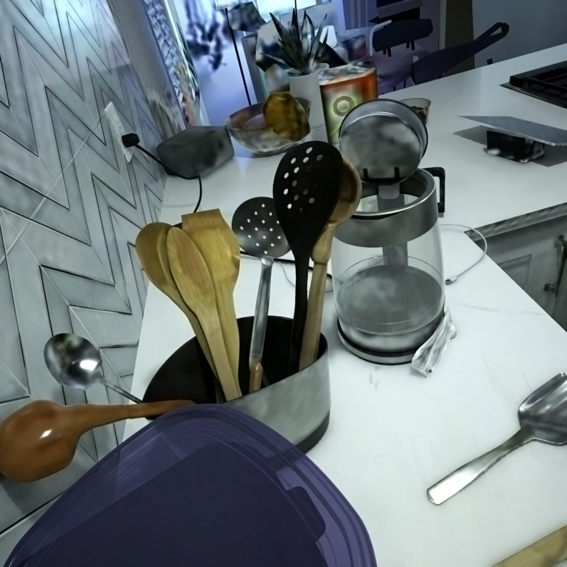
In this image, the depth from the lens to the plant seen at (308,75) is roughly 1.31 meters.
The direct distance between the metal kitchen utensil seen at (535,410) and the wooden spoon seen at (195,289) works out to 0.42 meters.
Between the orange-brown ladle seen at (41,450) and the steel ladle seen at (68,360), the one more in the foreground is the orange-brown ladle.
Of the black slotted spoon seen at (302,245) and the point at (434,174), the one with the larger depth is the point at (434,174).
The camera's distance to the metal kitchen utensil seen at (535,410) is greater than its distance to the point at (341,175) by 0.09 meters.
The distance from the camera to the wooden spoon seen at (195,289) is 0.47 meters.
